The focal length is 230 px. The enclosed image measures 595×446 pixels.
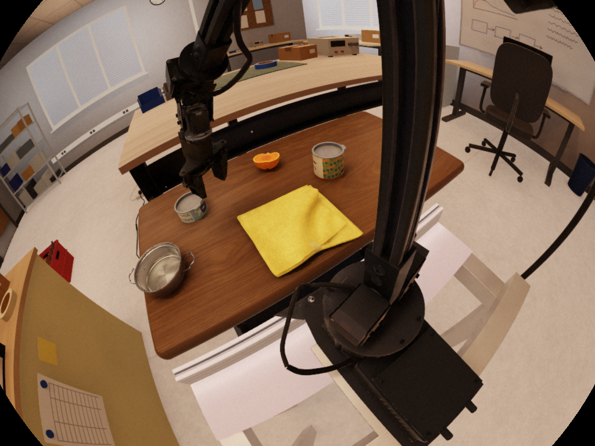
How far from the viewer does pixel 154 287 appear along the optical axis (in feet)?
1.099

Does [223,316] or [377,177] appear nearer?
[223,316]

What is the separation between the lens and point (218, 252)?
0.374 meters

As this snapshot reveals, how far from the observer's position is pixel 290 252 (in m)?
0.342

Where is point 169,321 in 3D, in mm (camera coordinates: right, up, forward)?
(-192, -148, 294)

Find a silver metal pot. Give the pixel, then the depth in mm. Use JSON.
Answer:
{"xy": [166, 265], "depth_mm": 365}

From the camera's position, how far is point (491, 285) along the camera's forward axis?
11.66 inches

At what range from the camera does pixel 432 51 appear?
50 millimetres

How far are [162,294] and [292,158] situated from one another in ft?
1.310

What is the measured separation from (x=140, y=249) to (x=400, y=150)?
1.593ft

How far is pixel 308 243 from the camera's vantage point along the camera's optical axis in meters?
0.350

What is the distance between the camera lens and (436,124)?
0.077m

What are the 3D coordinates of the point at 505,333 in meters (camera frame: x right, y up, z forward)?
(0.291, -0.154, 0.208)

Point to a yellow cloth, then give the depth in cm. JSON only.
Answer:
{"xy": [319, 226], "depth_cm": 37.5}

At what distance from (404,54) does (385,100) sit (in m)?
0.020

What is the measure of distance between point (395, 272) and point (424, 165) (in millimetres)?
71

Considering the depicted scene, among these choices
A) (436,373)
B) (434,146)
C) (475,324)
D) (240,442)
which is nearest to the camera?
(434,146)

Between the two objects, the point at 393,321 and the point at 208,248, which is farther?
the point at 208,248

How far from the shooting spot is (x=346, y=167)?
1.608 ft

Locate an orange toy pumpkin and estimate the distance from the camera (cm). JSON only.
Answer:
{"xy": [268, 163], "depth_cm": 48.8}
